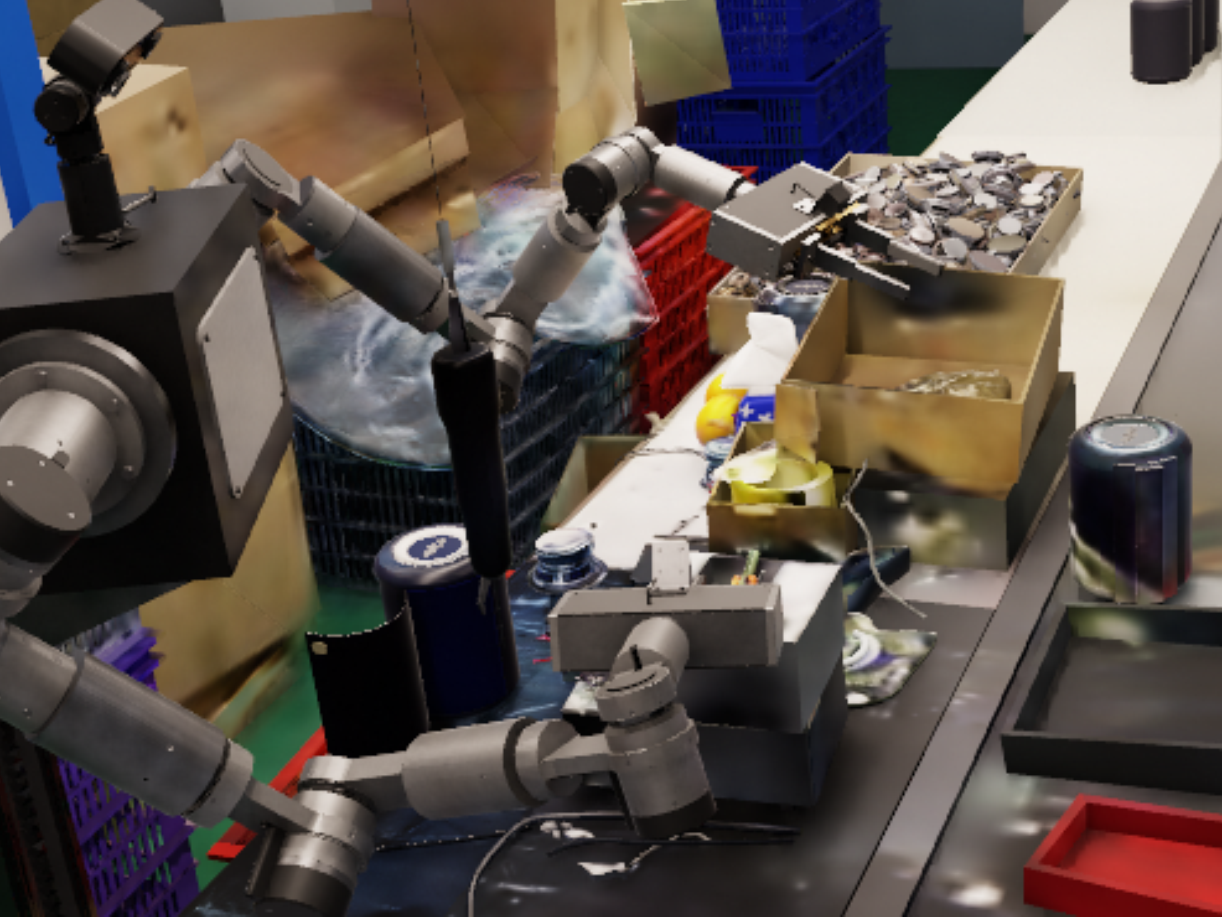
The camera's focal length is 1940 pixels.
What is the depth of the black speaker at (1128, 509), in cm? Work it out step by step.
Physical span ≈ 11.0 cm
Edges: (1068, 509), (1192, 509)
Span in the image = 1192 - 1068 = 124 px
Depth = focal length · physical span / span in the image = 1940 · 11.0 / 124 = 172.1 cm
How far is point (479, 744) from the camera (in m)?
1.284
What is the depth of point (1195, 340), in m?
2.382
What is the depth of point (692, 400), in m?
2.364
